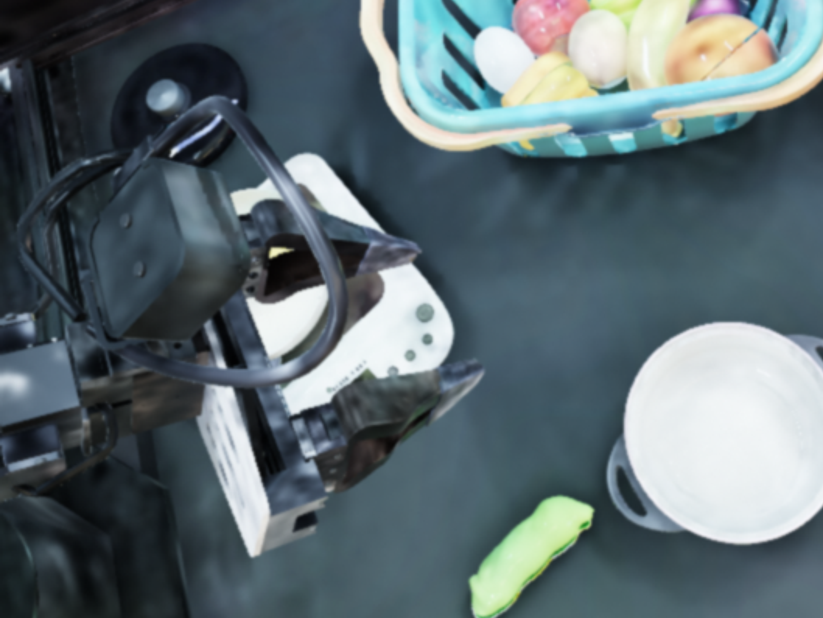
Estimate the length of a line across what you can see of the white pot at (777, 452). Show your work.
Actual size ~ 11.7 cm
Edges: (712, 539), (754, 325)
Apparent size = sqrt((754 - 712)**2 + (539 - 325)**2) = 218 px
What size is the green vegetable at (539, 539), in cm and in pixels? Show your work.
Actual size ~ 8.2 cm
Edges: (473, 606), (578, 501)
Apparent size = sqrt((578 - 473)**2 + (606 - 501)**2) = 148 px
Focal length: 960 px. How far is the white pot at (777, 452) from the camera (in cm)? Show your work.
Depth = focal length * actual size / apparent size = 960 * 11.7 / 218 = 51.5 cm
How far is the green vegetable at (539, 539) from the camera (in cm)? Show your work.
Depth = focal length * actual size / apparent size = 960 * 8.2 / 148 = 53.2 cm
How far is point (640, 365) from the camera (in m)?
0.596
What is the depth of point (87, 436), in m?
0.357
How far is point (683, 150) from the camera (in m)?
0.641
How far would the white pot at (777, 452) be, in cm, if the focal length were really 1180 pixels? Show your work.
Depth = focal length * actual size / apparent size = 1180 * 11.7 / 218 = 63.3 cm
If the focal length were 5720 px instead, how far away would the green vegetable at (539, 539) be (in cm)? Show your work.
Depth = focal length * actual size / apparent size = 5720 * 8.2 / 148 = 316.9 cm
